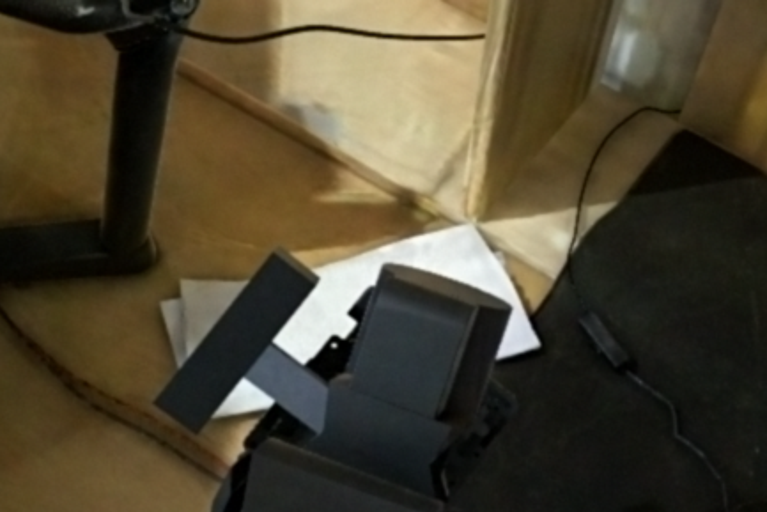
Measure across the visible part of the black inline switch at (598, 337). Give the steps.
Real span ≈ 5.8 cm
Edges: (581, 315), (623, 368)
Span in pixels = sqrt((623 - 581)^2 + (368 - 315)^2) = 68 px
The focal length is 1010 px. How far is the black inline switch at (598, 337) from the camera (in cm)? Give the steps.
Depth = focal length * real span / span in pixels = 1010 * 5.8 / 68 = 86.1 cm
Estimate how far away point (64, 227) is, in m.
0.853
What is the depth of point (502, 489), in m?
0.792
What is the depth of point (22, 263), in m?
0.833
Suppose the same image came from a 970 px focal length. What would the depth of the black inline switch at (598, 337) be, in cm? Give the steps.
Depth = focal length * real span / span in pixels = 970 * 5.8 / 68 = 82.7 cm
